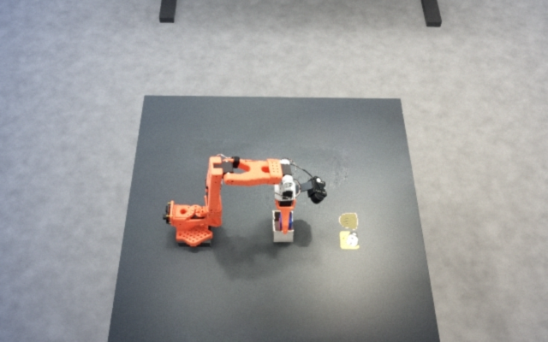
<question>Pixel [383, 256] or pixel [283, 79]: which one is nearer the camera?</question>
<answer>Pixel [383, 256]</answer>
<question>Pixel [8, 147] or pixel [366, 278]: which one is nearer the camera?</question>
<answer>Pixel [366, 278]</answer>
<question>Pixel [95, 91] or pixel [288, 328]: which one is nearer the camera?</question>
<answer>Pixel [288, 328]</answer>
<question>what's the real distance pixel [288, 328] to pixel [8, 147]</question>
<answer>Around 1.72 m</answer>
<question>what depth is pixel [223, 215] at</question>
<answer>Around 1.68 m</answer>
<question>Not the pixel distance, the real one: how far is pixel [383, 256] from pixel [283, 79]?</question>
<answer>Around 1.51 m</answer>
